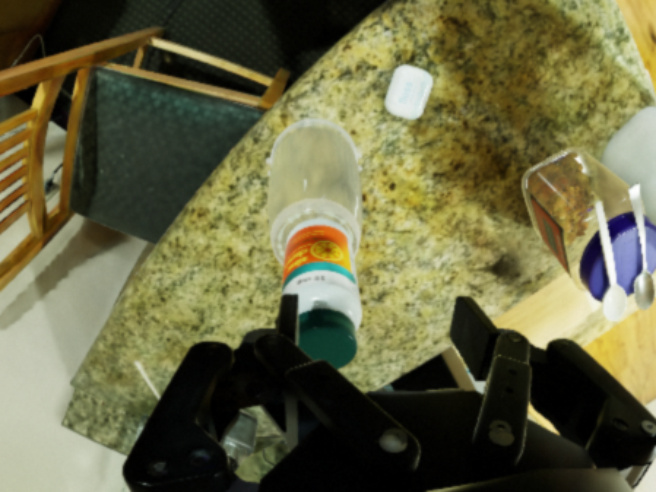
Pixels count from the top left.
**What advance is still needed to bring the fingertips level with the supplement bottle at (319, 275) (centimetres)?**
5.3 centimetres

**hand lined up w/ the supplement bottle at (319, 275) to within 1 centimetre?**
no

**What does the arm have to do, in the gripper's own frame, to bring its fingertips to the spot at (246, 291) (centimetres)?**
left by 13.2 centimetres, down by 14.1 centimetres and forward by 37.2 centimetres

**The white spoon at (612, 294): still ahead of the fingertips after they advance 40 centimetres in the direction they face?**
no

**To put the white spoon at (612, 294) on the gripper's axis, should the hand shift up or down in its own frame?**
down

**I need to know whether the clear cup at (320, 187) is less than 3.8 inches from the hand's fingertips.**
no

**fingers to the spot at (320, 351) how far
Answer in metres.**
0.052 metres

